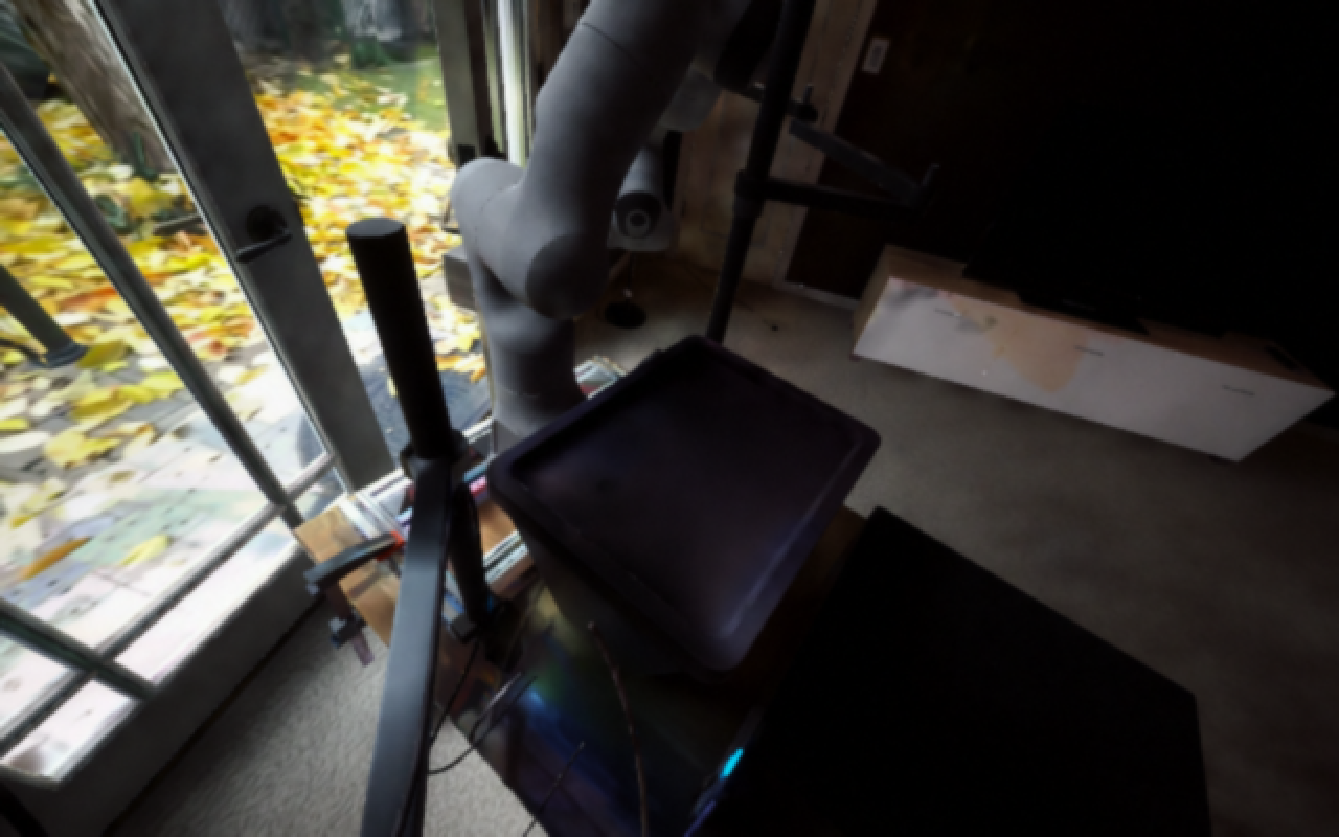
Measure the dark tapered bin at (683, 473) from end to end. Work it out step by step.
Actual size ~ 27.9 cm
Opposite edges: (565, 414), (803, 565)
Size in pixels = sqrt((803 - 565)**2 + (565 - 414)**2) = 282 px
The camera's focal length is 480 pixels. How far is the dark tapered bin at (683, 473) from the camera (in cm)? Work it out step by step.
Depth = focal length * actual size / size in pixels = 480 * 27.9 / 282 = 47.5 cm
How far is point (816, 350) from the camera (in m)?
2.45
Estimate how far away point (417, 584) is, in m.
0.28
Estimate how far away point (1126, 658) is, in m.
0.51
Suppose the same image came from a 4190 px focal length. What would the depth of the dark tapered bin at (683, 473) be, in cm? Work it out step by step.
Depth = focal length * actual size / size in pixels = 4190 * 27.9 / 282 = 414.5 cm
